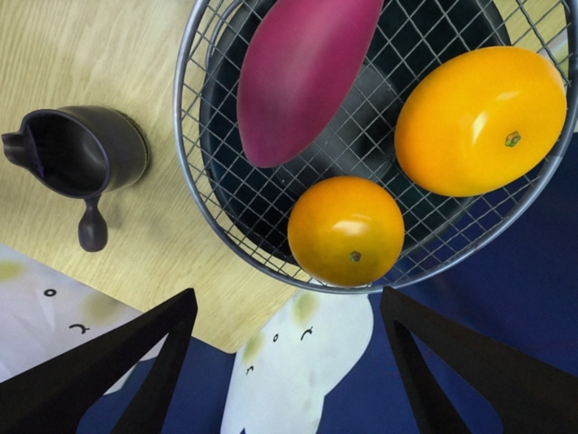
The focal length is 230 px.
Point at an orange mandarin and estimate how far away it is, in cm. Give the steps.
Position in the image: (345, 217)
Edges: (287, 231), (404, 231)
Apparent size = 404 - 287 = 117 px
Real size ≈ 7.0 cm
Distance from the camera = focal length × real size / apparent size = 230 × 7.0 / 117 = 13.8 cm
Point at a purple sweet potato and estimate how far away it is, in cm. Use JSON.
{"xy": [305, 39], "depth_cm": 9.8}
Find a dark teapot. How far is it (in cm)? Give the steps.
Position in the image: (112, 145)
Edges: (53, 190), (133, 123)
Apparent size = √((133 - 53)² + (190 - 123)²) = 104 px
Real size ≈ 12.2 cm
Distance from the camera = focal length × real size / apparent size = 230 × 12.2 / 104 = 27.0 cm
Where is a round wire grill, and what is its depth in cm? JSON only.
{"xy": [539, 185], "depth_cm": 16.8}
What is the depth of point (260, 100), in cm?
11.0
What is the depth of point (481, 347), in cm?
6.1
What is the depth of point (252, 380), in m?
0.39
